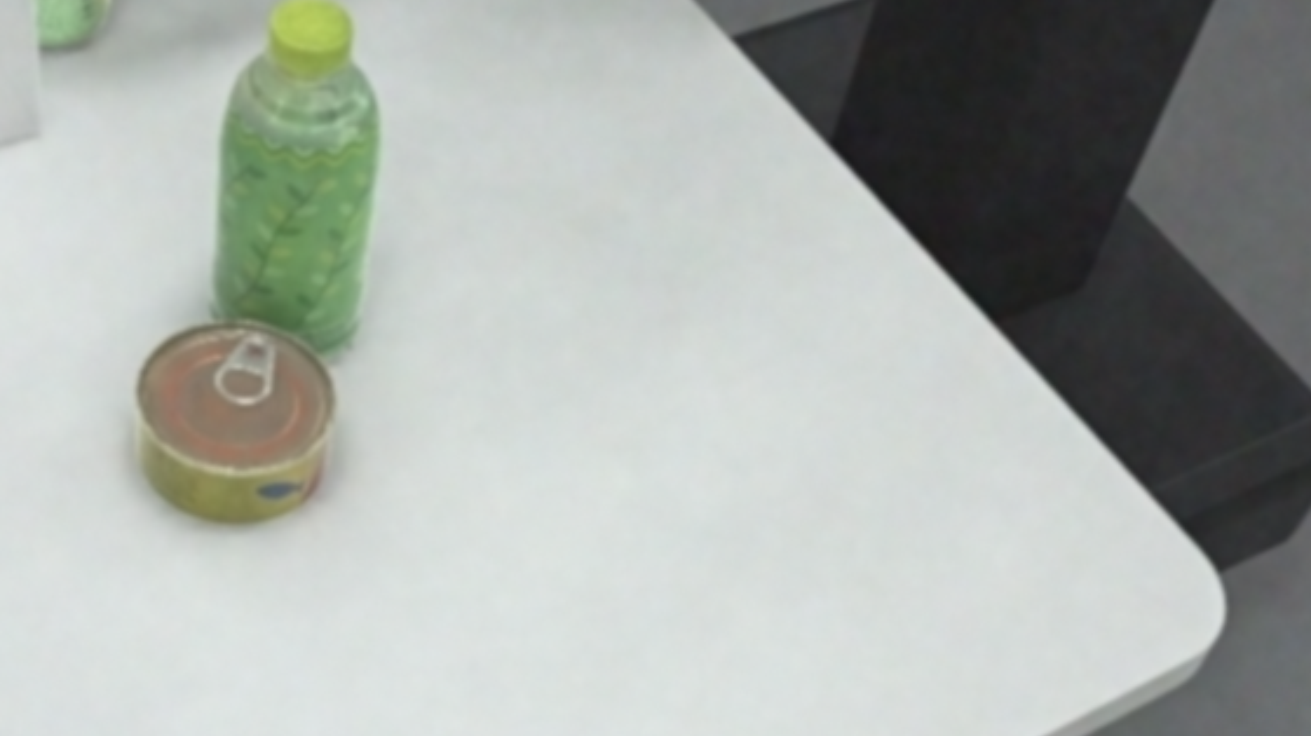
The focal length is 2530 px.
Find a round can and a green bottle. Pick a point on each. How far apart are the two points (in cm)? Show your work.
Round can: at (207, 451), depth ~ 93.4 cm
Green bottle: at (268, 181), depth ~ 92.2 cm
Gap across the image ~ 10.0 cm
Depth gap = 93.4 - 92.2 = 1.2 cm
Distance = sqrt(gap across the image**2 + depth gap**2) = sqrt(10.0**2 + 1.2**2) = 10.1 cm
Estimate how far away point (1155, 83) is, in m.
1.740
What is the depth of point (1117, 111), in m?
1.741
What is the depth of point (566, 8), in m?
1.155
